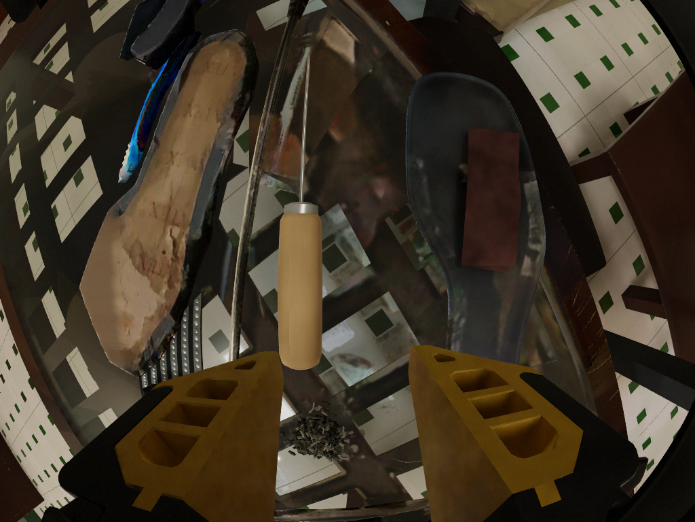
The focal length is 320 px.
Euclidean distance the awl at pixel (290, 309) to the spot at pixel (580, 196):
41.3 centimetres.
the red brown sandpaper at pixel (482, 242) ↔ the tan insole at pixel (139, 285) distance:
19.8 centimetres.
the tan insole at pixel (139, 285) distance to camera:
16.4 centimetres.
the spot at pixel (467, 149) distance from viewpoint:
15.3 centimetres.
Euclidean the spot at pixel (471, 336)–the spot at pixel (414, 404):
7.9 centimetres.
the awl at pixel (290, 309) z-depth:
15.0 centimetres.
